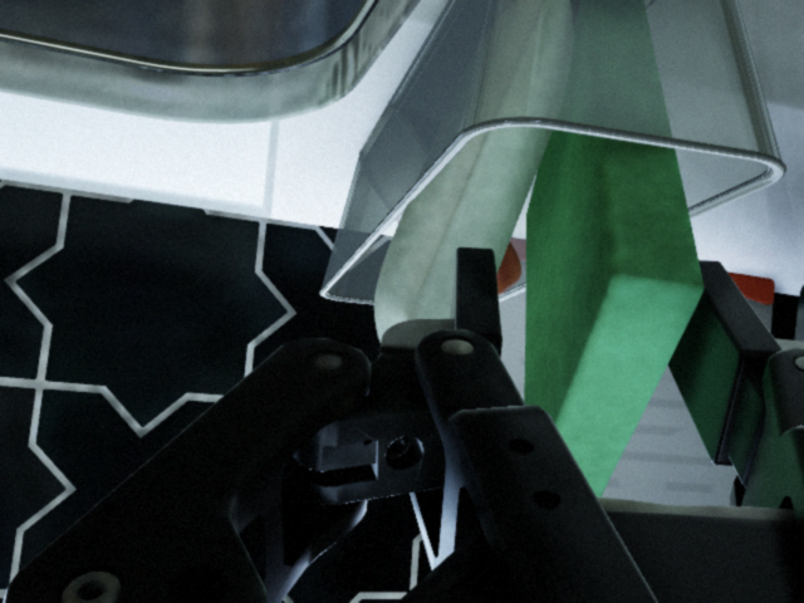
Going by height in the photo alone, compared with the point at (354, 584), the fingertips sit higher.
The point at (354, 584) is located 0.362 m from the end effector's fingertips.
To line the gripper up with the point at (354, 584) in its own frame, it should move 0.073 m left and 0.288 m down.
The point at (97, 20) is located 0.264 m from the end effector's fingertips.
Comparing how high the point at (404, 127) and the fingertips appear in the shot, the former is higher.
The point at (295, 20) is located 0.220 m from the end effector's fingertips.
